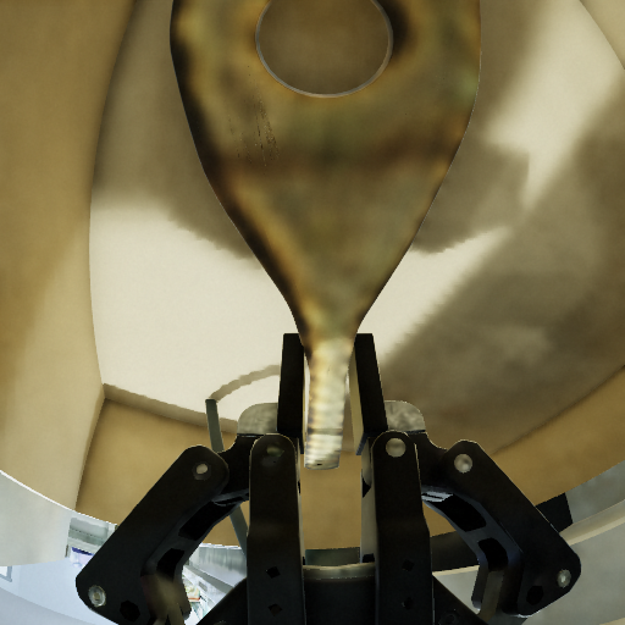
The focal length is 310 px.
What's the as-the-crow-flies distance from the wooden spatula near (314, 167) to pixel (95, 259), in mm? 117
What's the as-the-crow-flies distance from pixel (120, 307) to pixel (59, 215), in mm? 71
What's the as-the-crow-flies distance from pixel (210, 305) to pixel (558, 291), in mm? 192
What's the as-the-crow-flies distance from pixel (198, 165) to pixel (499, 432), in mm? 382
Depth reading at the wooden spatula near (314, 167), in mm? 57
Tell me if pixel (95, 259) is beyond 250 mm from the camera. no
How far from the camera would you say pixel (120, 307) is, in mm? 139
